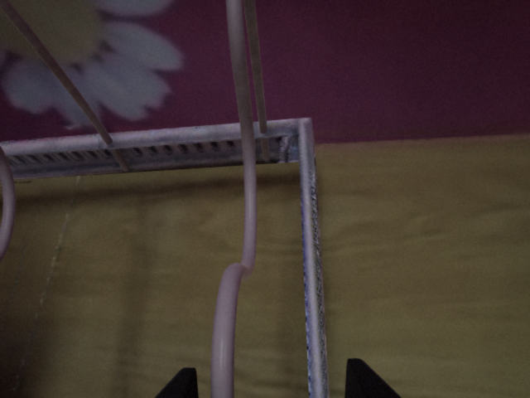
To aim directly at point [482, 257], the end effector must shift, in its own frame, down.
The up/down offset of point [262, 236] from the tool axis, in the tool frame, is 7.5 centimeters down.
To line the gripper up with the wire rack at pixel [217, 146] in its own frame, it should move 3.2 centimeters left and 1.4 centimeters down.
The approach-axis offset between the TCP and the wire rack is 22.9 centimeters.
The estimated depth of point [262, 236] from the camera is 34.4 centimeters.
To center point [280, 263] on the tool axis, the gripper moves 0.8 centimeters right and 8.6 centimeters down.
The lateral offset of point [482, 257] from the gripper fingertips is 13.0 centimeters right.
